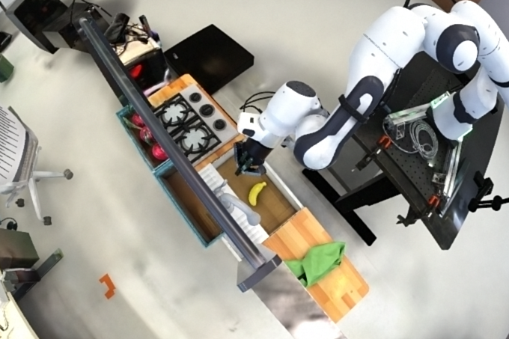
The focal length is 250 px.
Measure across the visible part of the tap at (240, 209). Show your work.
Physical size ≈ 12.9 cm
Edges: (221, 195), (259, 222)
Apparent size = √((259 - 221)² + (222 - 195)²) = 47 px
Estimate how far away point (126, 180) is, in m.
1.441
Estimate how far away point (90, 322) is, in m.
1.207
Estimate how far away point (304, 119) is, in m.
0.559
